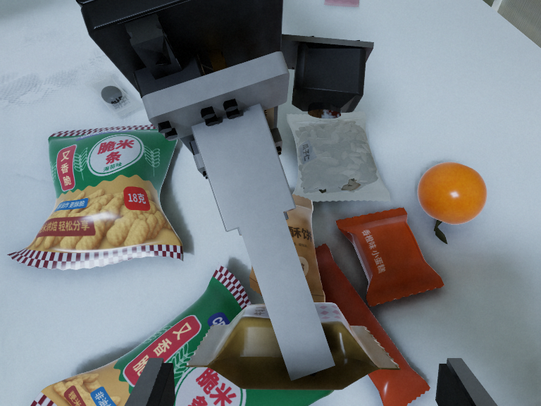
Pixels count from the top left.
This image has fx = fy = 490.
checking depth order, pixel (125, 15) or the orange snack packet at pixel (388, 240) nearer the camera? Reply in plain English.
Pixel (125, 15), it seems.
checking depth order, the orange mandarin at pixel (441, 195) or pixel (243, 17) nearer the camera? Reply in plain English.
Pixel (243, 17), it seems.
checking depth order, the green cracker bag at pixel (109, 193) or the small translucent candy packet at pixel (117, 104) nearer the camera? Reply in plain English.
The green cracker bag, it seems.
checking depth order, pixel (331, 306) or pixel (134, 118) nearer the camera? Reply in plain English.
Pixel (331, 306), it seems.
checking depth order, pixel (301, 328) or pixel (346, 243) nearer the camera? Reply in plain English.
Pixel (301, 328), it seems.
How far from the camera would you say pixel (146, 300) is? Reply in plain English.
I'd estimate 32 centimetres.
